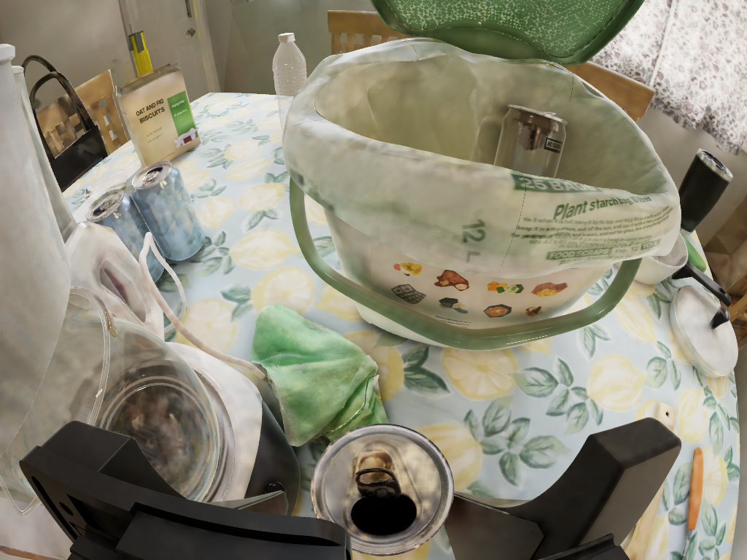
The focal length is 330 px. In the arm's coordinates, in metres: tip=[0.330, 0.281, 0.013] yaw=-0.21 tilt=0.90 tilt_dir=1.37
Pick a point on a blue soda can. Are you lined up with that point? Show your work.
Blue soda can: at (165, 187)
Spot straight below the gripper: (365, 502)
Error right in the picture ≈ -0.218 m
Error up in the picture ≈ 0.274 m
Picture right, in the arm's axes = (cos(yaw), sin(yaw)) = (cos(-0.21), sin(-0.21)) = (0.978, -0.208)
Picture up, in the arm's axes = (-sin(yaw), cos(yaw)) = (0.208, 0.978)
Move = error right · picture right + error up · picture up = -0.218 · (0.978, -0.208) + 0.274 · (0.208, 0.978) = (-0.156, 0.313) m
Target = tip + move = (0.330, 0.281) + (-0.156, 0.313) = (0.174, 0.594) m
Distance to move = √((-0.156)² + 0.313²) = 0.350 m
Lined up (within 0.02 m)? 0.350 ≥ 0.02, so no
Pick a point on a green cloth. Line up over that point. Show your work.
Green cloth: at (311, 386)
Spot straight below the gripper: (365, 502)
Error right in the picture ≈ -0.038 m
Error up in the picture ≈ 0.084 m
Picture right, in the arm's axes = (cos(yaw), sin(yaw)) = (cos(-0.21), sin(-0.21)) = (0.978, -0.208)
Picture up, in the arm's axes = (-sin(yaw), cos(yaw)) = (0.208, 0.978)
Move = error right · picture right + error up · picture up = -0.038 · (0.978, -0.208) + 0.084 · (0.208, 0.978) = (-0.020, 0.090) m
Target = tip + move = (0.330, 0.281) + (-0.020, 0.090) = (0.310, 0.371) m
Distance to move = √((-0.020)² + 0.090²) = 0.092 m
Lined up already (within 0.02 m)? 0.092 ≥ 0.02, so no
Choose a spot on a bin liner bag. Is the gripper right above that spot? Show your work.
Bin liner bag: at (354, 160)
Spot straight below the gripper: (365, 502)
Error right in the picture ≈ -0.002 m
Error up in the picture ≈ 0.146 m
Picture right, in the arm's axes = (cos(yaw), sin(yaw)) = (cos(-0.21), sin(-0.21)) = (0.978, -0.208)
Picture up, in the arm's axes = (-sin(yaw), cos(yaw)) = (0.208, 0.978)
Move = error right · picture right + error up · picture up = -0.002 · (0.978, -0.208) + 0.146 · (0.208, 0.978) = (0.028, 0.143) m
Target = tip + move = (0.330, 0.281) + (0.028, 0.143) = (0.358, 0.424) m
Distance to move = √(0.028² + 0.143²) = 0.146 m
Lined up (within 0.02 m)? 0.146 ≥ 0.02, so no
